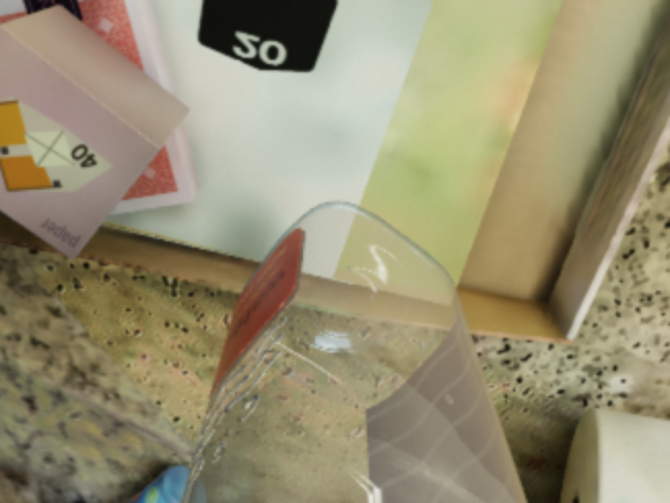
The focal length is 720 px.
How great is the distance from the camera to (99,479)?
0.433m

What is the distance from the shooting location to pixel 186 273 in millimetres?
331

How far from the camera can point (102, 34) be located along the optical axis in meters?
0.278

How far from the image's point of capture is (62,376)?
1.315 feet

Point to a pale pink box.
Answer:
[9, 132]

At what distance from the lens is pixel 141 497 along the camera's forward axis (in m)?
0.413

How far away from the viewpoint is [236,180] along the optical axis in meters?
0.321

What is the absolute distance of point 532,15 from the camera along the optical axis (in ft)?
0.947

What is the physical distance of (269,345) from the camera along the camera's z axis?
0.158 metres
